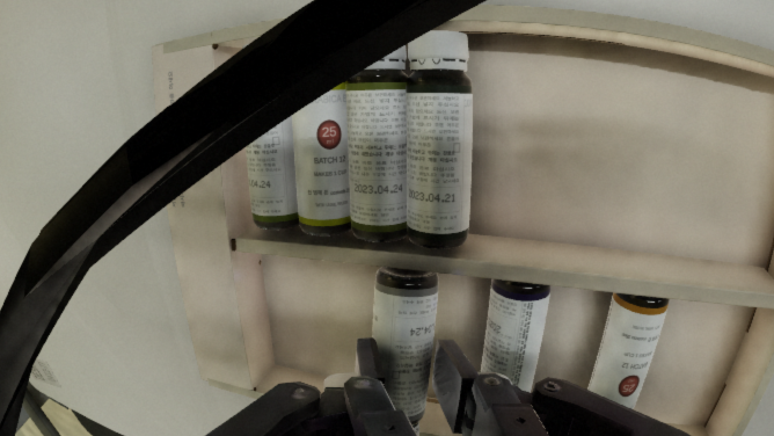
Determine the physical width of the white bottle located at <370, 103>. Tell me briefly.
The estimated width of the white bottle located at <370, 103> is 2.1 cm.

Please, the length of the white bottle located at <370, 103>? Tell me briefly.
Along its longest axis, the white bottle located at <370, 103> measures 6.3 cm.

